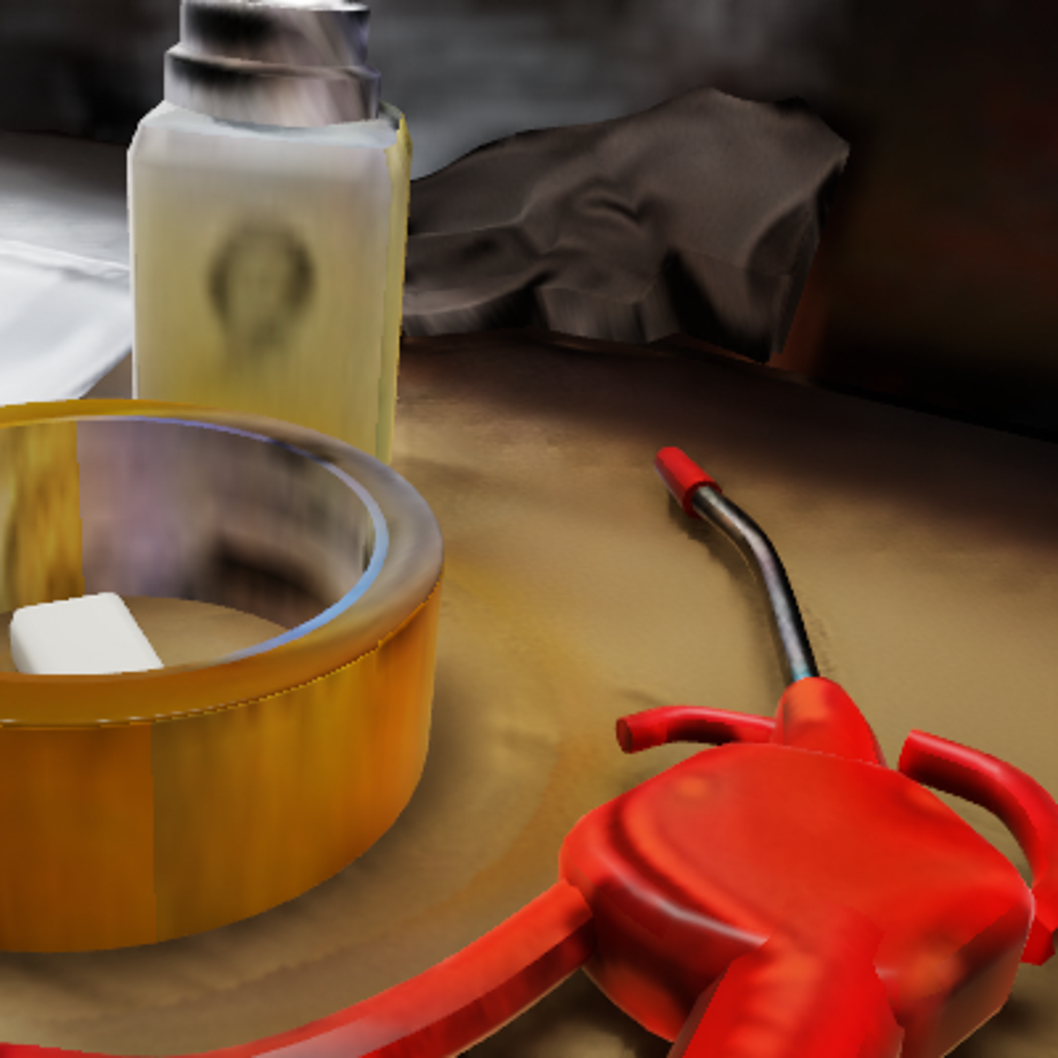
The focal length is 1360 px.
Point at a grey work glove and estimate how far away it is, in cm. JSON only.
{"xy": [649, 260], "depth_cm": 41.8}
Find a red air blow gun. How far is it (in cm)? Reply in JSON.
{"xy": [858, 908], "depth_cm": 16.9}
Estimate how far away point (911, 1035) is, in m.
0.161
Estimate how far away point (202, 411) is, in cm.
25.6
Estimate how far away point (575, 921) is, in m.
0.174
